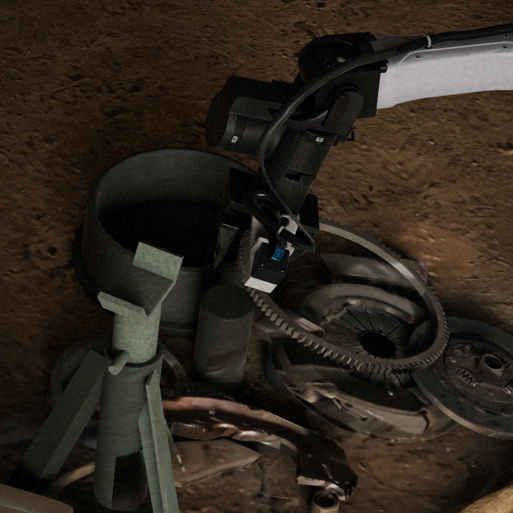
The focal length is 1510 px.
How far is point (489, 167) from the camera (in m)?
1.989
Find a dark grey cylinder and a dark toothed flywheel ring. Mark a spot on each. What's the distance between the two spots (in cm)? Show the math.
Dark grey cylinder: pixel (224, 334), depth: about 156.0 cm
Dark toothed flywheel ring: pixel (300, 332), depth: about 154.8 cm
Offset in the image plane: about 7.7 cm
Depth offset = 156.0 - 154.8 = 1.2 cm
Distance = sqrt(offset in the image plane^2 + depth offset^2) = sqrt(7.7^2 + 1.2^2) = 7.8 cm
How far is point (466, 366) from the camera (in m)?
1.636
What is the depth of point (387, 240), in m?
1.850
